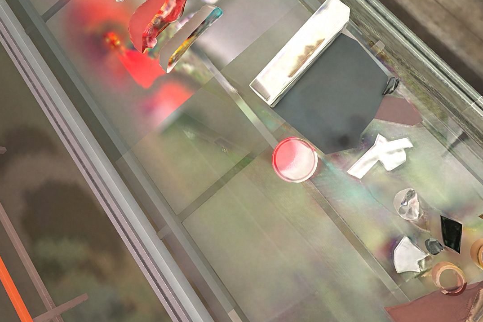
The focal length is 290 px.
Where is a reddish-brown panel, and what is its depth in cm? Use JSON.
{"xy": [387, 111], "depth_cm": 117.3}
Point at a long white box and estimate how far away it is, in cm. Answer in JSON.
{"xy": [269, 85], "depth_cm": 112.7}
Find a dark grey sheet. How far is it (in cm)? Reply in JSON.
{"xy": [334, 86], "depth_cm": 122.0}
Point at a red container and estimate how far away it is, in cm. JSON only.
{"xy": [296, 156], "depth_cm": 99.7}
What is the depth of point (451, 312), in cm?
103.0
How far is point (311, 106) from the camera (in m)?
1.221
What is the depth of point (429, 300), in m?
1.031
